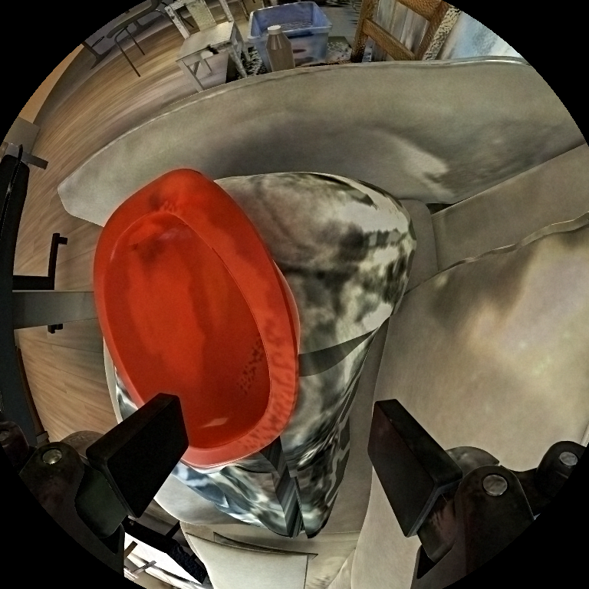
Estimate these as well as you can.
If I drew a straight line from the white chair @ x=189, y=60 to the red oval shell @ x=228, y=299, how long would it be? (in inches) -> About 45 inches, straight-line.
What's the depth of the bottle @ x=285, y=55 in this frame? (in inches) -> It's 12 inches away.
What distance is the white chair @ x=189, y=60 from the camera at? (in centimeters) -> Depth: 53 centimeters.
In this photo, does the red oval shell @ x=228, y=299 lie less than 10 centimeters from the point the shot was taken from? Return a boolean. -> False
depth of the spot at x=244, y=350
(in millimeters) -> The camera is 213 millimeters from the spot at x=244, y=350.
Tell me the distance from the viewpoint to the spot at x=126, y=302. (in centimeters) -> About 18 centimeters.
